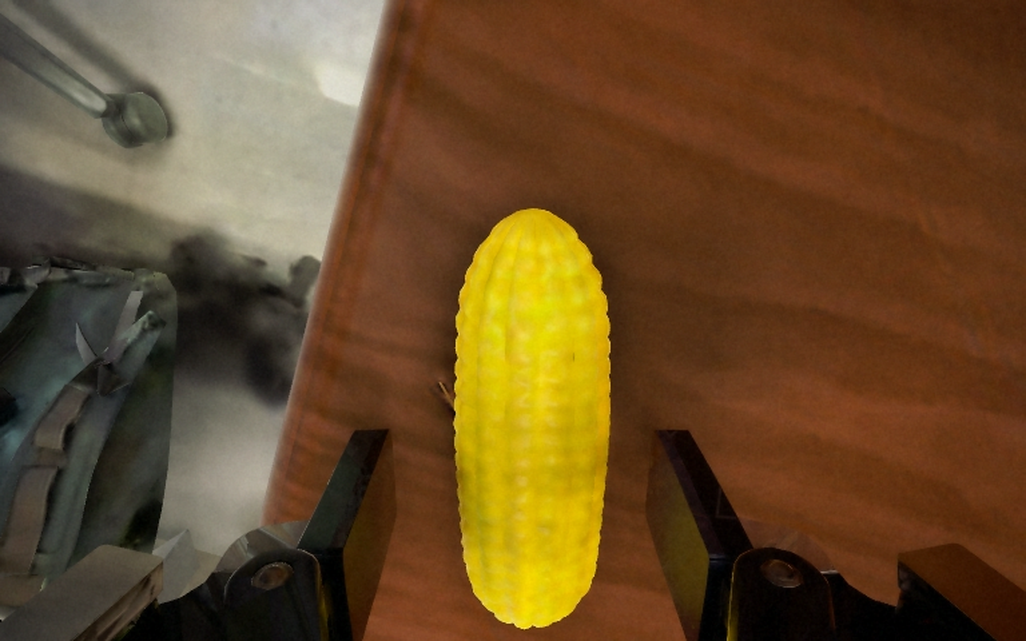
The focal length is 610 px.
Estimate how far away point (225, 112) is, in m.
0.843
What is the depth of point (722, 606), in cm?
8.8
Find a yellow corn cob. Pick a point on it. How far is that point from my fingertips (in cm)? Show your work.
Where the fingertips would meet: at (520, 461), depth ≈ 12.9 cm
Yellow corn cob: at (537, 557), depth ≈ 11.5 cm
Ahead = object depth − fingertip depth = 11.5 − 12.9 = -1.4 cm
Right of the fingertips ≈ 0.3 cm
Down from the fingertips ≈ 1.5 cm
Straight-line distance = √(ahead² + right² + down²) = √((-1.4)² + 0.3² + 1.5²) = 2.1 cm
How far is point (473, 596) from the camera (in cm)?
15.5
